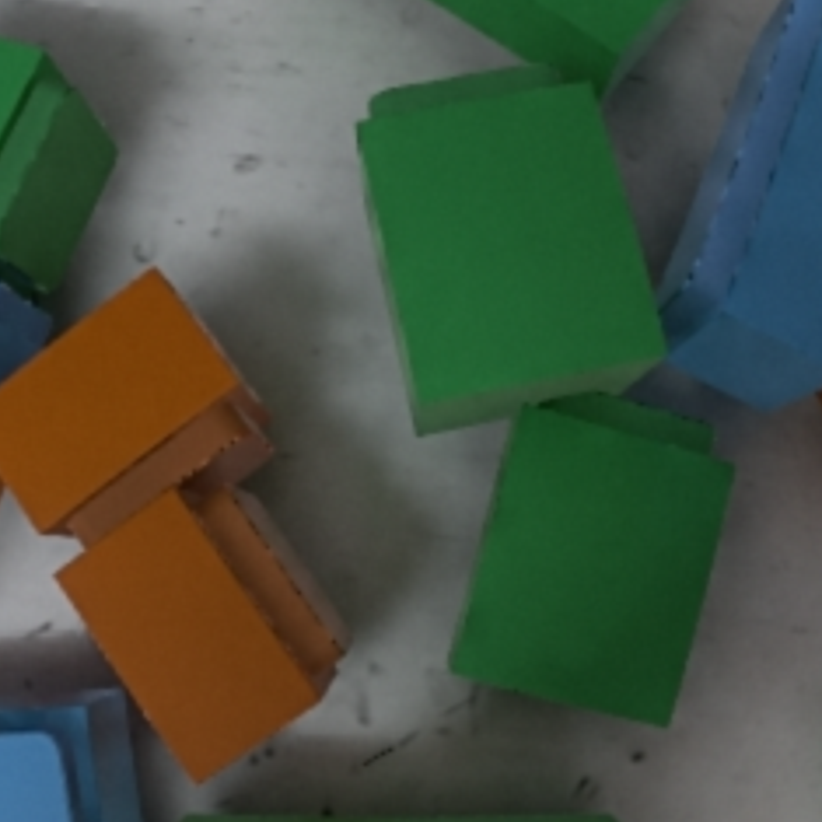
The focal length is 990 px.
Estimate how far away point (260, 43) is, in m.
0.153
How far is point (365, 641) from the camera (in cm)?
14.8
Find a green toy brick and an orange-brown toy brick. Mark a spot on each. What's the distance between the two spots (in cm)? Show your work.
Green toy brick: at (505, 274), depth ≈ 11.8 cm
Orange-brown toy brick: at (169, 617), depth ≈ 11.8 cm
Offset across the image ≈ 5.8 cm
Depth offset = 11.8 - 11.8 = 0.0 cm
Distance = √(offset across the image² + depth offset²) = √(5.8² + 0.0²) = 5.8 cm
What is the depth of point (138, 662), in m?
0.117
